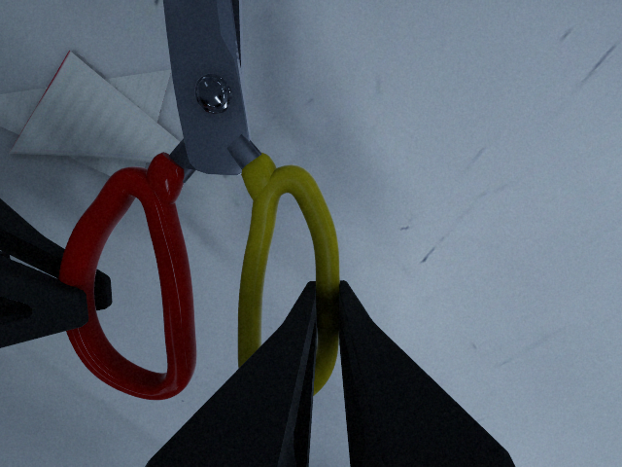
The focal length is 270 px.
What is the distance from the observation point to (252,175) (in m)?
0.092

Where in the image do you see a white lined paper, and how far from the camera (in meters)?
(15, 121), 0.207 meters

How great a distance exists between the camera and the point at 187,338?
114mm

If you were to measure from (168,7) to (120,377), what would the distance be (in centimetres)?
13.7

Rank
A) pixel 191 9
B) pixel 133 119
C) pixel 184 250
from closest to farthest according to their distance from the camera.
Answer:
pixel 191 9 < pixel 184 250 < pixel 133 119

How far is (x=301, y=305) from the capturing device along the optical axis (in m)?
0.087

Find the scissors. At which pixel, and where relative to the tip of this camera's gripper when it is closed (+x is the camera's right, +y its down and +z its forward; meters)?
(202,75), offset (-0.040, -0.073, -0.028)

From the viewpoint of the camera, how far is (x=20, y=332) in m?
0.108

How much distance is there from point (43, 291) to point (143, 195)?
52 mm

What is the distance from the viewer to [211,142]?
0.091 meters

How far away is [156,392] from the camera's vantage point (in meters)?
0.121

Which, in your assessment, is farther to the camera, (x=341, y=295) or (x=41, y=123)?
(x=41, y=123)

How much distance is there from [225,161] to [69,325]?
87 millimetres

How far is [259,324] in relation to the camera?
11.1 centimetres

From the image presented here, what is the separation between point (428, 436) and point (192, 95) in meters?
0.104

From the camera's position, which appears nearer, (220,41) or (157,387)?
(220,41)

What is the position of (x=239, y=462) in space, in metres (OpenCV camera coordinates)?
(-0.010, 0.033, 0.040)

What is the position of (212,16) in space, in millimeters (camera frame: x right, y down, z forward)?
(-28, -63, 81)

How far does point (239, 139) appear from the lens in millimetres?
91
